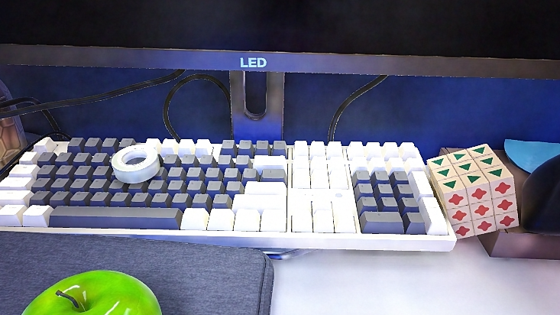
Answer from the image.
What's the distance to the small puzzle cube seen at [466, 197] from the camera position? About 13.0 inches
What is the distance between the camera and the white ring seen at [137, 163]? About 14.5 inches
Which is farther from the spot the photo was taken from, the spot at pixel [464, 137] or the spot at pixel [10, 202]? The spot at pixel [464, 137]
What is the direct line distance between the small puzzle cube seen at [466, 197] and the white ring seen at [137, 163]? About 12.0 inches
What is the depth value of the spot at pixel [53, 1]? About 10.8 inches
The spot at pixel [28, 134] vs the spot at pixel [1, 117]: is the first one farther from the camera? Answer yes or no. Yes
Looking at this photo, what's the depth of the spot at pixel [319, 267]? About 13.5 inches
